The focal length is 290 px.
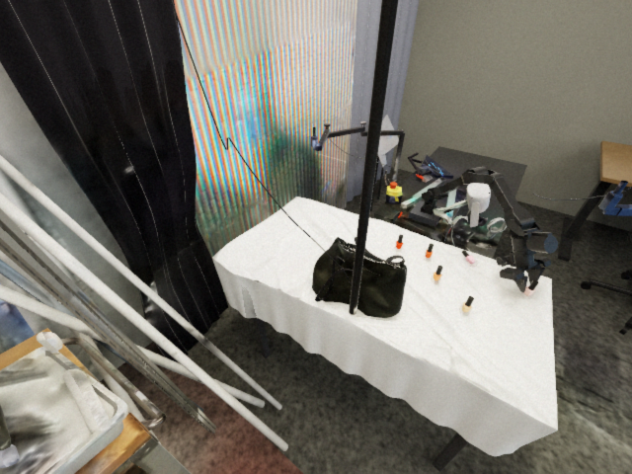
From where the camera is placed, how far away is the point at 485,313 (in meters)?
1.052

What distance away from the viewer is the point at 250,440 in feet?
4.683

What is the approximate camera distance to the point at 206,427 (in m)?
1.350

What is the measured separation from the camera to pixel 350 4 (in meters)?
1.896

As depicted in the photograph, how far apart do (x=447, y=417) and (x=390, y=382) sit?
0.666ft

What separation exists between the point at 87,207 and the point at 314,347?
1.159m

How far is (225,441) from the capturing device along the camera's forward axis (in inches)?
56.02

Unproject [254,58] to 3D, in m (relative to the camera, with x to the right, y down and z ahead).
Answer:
(-0.327, -0.935, 1.523)

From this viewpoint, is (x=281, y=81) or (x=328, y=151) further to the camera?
(x=328, y=151)

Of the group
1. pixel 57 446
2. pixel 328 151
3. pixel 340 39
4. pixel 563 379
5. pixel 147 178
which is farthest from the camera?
pixel 328 151

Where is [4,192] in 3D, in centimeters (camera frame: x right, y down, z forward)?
(-113.3, -16.4, 102.6)

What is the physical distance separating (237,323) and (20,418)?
1.337 metres

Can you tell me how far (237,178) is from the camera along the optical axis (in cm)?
175.7

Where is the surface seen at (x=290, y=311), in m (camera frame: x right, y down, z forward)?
(-0.105, 0.301, 1.179)

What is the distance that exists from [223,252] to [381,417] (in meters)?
1.160

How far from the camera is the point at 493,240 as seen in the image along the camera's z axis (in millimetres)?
1428

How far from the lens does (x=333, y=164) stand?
2.496 metres

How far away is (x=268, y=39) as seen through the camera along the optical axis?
5.058 ft

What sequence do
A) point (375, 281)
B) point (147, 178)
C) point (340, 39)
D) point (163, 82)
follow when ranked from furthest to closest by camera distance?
point (340, 39) > point (147, 178) > point (163, 82) > point (375, 281)

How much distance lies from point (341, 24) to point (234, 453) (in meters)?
2.533

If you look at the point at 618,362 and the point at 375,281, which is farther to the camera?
the point at 618,362

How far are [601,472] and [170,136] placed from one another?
238.8cm

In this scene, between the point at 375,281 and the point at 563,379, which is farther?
the point at 563,379
